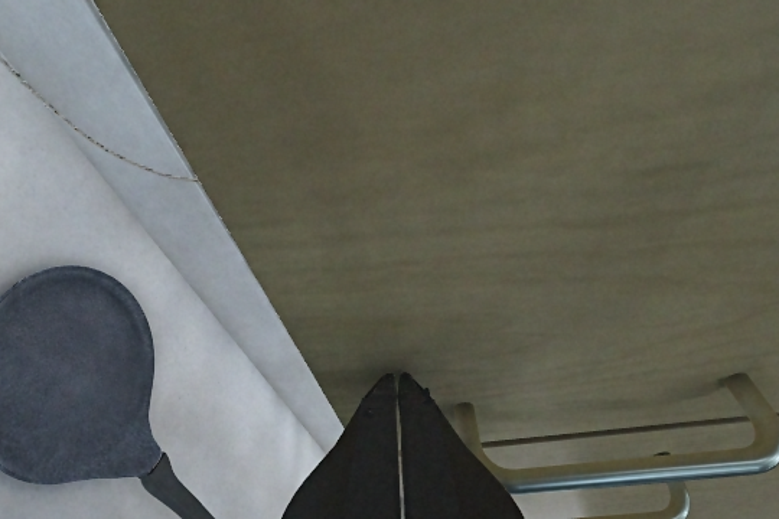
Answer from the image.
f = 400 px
how much to move the arm left or right and up or down so it lines up with the spot at (88, 10)
Left: 276 mm, up: 143 mm.
How far are you from the blue-grey flat pan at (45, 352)? Measure from the fingertips.
410 mm.
side-to-side offset of the spot at (43, 326) from fingertips
Left: 333 mm.
Tell me the distance from the viewpoint to the spot at (88, 10).
356 mm.
